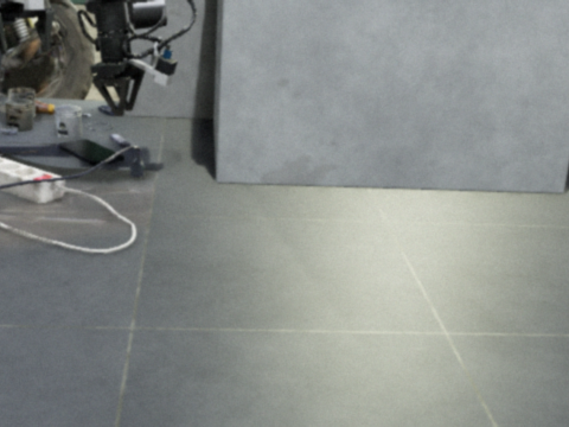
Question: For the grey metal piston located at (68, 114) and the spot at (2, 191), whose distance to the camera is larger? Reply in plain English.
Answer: It would be the grey metal piston located at (68, 114).

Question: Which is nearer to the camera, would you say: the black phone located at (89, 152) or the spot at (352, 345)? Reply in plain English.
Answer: The spot at (352, 345).

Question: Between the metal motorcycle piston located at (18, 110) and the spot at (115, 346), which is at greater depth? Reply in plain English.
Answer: The metal motorcycle piston located at (18, 110) sits farther back.

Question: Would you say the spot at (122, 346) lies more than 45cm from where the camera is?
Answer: Yes.

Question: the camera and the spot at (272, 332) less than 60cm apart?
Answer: No.

